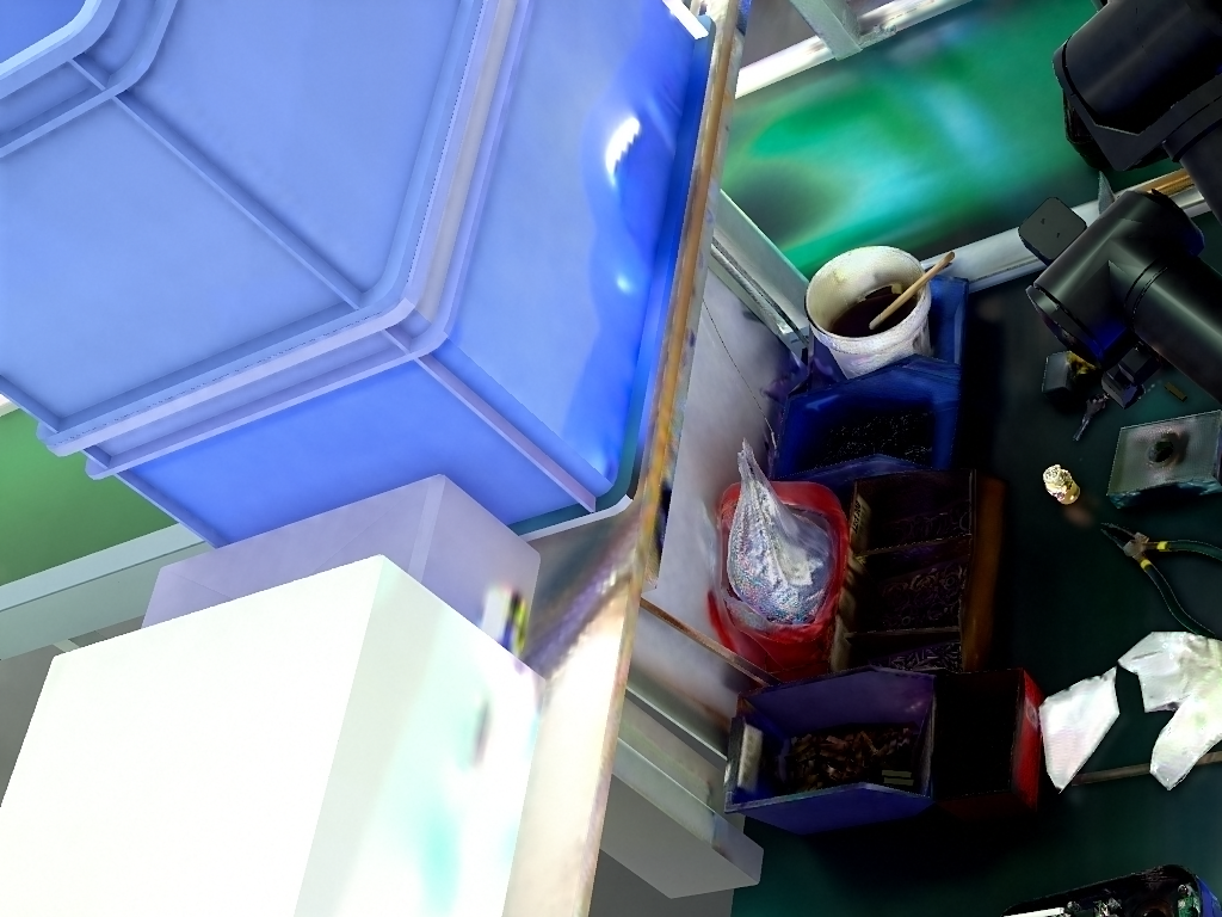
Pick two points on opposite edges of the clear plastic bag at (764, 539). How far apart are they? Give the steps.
Real size ≈ 8.7 cm
Edge pixels: (728, 571), (794, 514)
Apparent size = √((794 − 728)² + (571 − 514)²) = 87 px
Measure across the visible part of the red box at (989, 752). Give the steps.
Real size ≈ 13.5 cm
Edge pixels: (985, 820), (994, 670)
Apparent size = √((994 − 985)² + (820 − 670)²) = 150 px
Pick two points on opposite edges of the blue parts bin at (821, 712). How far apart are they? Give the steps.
Real size ≈ 20.2 cm
Edge pixels: (727, 749), (937, 749)
Apparent size = 937 − 727 = 210 px
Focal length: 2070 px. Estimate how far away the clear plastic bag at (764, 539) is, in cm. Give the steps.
Distance = focal length × real size / apparent size = 2070 × 8.7 / 87 = 207.0 cm
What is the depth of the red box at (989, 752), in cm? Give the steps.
Distance = focal length × real size / apparent size = 2070 × 13.5 / 150 = 186.3 cm
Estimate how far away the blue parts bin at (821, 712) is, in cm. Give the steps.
Distance = focal length × real size / apparent size = 2070 × 20.2 / 210 = 199.1 cm
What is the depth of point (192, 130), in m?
1.327
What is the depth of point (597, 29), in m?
1.741
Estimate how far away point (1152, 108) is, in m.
1.457
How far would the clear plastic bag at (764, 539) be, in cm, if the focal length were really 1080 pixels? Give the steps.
Distance = focal length × real size / apparent size = 1080 × 8.7 / 87 = 108.0 cm
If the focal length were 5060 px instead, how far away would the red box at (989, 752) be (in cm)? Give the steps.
Distance = focal length × real size / apparent size = 5060 × 13.5 / 150 = 455.4 cm
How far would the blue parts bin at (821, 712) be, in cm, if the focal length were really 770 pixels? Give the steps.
Distance = focal length × real size / apparent size = 770 × 20.2 / 210 = 74.1 cm
